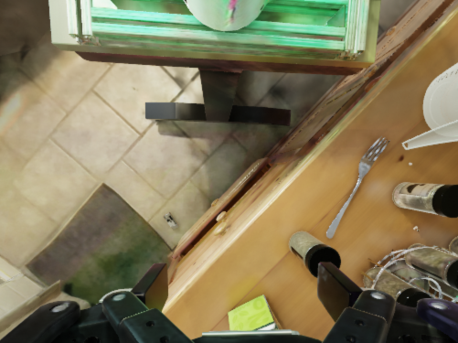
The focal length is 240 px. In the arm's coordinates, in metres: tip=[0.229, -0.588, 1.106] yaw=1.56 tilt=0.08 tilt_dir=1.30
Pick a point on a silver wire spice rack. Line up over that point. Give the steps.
Silver wire spice rack: at (420, 283)
Spot straight below the gripper: (217, 183)
Error right in the picture ≈ 0.341 m
Error up in the picture ≈ -0.129 m
Picture right, in the arm's axes = (cos(yaw), sin(yaw)) = (cos(1.56), sin(1.56)) = (0.011, 1.000)
Picture up, in the arm's axes = (-sin(yaw), cos(yaw)) = (-1.000, 0.011)
Move = error right × picture right + error up × picture up = 0.341 × (0.011, 1.000) + (-0.129) × (-1.000, 0.011) = (0.133, 0.340) m
Goal = tip + move = (0.229, -0.588) + (0.133, 0.340) = (0.362, -0.248) m
Length of the move = √(0.133² + 0.340²) = 0.365 m
Already lined up (within 0.02 m)? 0.365 ≥ 0.02, so no
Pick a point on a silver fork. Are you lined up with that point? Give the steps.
Silver fork: at (366, 162)
Spot straight below the gripper: (217, 183)
Error right in the picture ≈ 0.231 m
Error up in the picture ≈ 0.079 m
Picture right, in the arm's axes = (cos(yaw), sin(yaw)) = (cos(1.56), sin(1.56)) = (0.011, 1.000)
Picture up, in the arm's axes = (-sin(yaw), cos(yaw)) = (-1.000, 0.011)
Move = error right × picture right + error up × picture up = 0.231 × (0.011, 1.000) + 0.079 × (-1.000, 0.011) = (-0.076, 0.232) m
Goal = tip + move = (0.229, -0.588) + (-0.076, 0.232) = (0.153, -0.356) m
Length of the move = √((-0.076)² + 0.232²) = 0.244 m
Lined up (within 0.02 m)? 0.244 ≥ 0.02, so no
